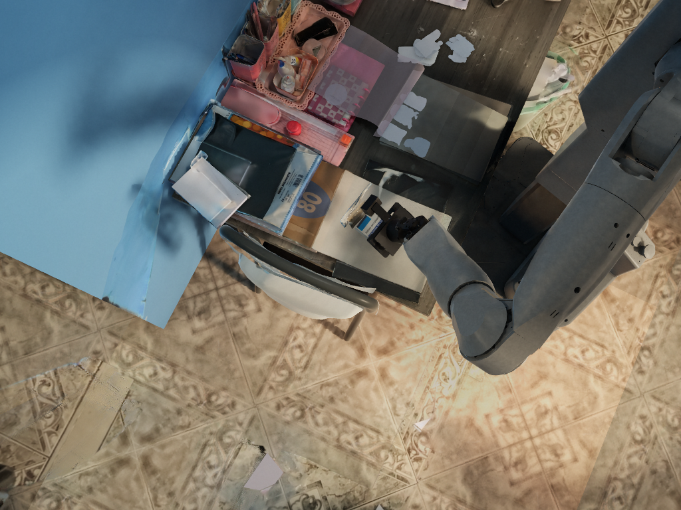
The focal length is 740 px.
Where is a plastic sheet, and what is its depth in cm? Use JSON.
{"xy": [484, 99], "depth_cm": 198.4}
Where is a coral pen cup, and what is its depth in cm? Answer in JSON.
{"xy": [241, 47], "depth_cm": 191.4}
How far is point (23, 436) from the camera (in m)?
2.49
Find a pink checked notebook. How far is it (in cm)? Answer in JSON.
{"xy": [326, 111], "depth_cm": 193.8}
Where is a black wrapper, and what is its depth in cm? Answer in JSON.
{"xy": [429, 191], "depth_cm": 192.7}
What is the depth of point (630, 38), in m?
1.25
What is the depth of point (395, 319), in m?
2.62
